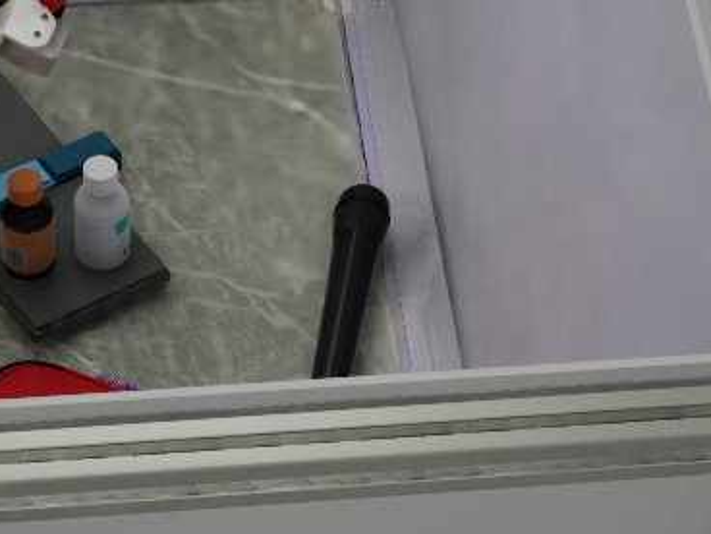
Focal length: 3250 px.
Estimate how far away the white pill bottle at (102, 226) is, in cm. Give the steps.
Actual span ≈ 4.3 cm
Opposite edges: (75, 226), (129, 226)
Apparent span = 129 − 75 = 54 px
Distance from the camera = focal length × actual span ÷ apparent span = 3250 × 4.3 ÷ 54 = 258.8 cm
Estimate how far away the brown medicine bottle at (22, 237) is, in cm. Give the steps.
Actual span ≈ 4.1 cm
Opposite edges: (2, 239), (53, 235)
Apparent span = √((53 − 2)² + (239 − 235)²) = 51 px
Distance from the camera = focal length × actual span ÷ apparent span = 3250 × 4.1 ÷ 51 = 261.3 cm
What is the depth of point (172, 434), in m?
1.459
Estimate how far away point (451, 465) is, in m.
1.464
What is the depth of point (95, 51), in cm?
285.6
